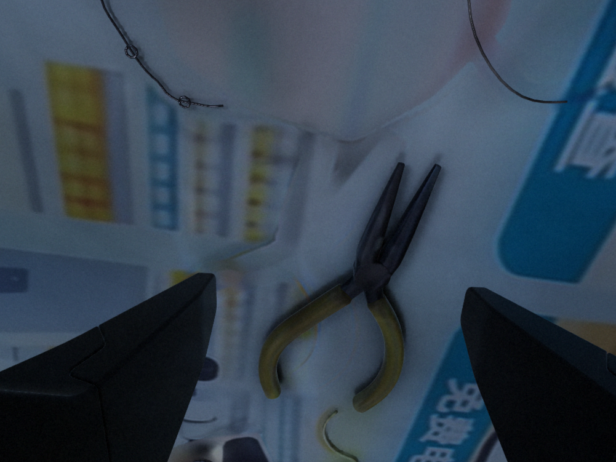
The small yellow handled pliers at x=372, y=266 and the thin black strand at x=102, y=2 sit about 121 millimeters from each other.
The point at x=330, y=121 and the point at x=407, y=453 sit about 196 millimeters from each other.
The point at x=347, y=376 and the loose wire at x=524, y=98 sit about 144 millimeters from each other.
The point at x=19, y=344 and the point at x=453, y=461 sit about 233 millimeters from each other.
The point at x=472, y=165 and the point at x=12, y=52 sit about 151 millimeters from each other.
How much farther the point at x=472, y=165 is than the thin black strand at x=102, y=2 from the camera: 29 millimeters.
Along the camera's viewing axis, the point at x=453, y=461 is 258 millimeters out.
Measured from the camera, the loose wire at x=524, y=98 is 144 millimeters away.
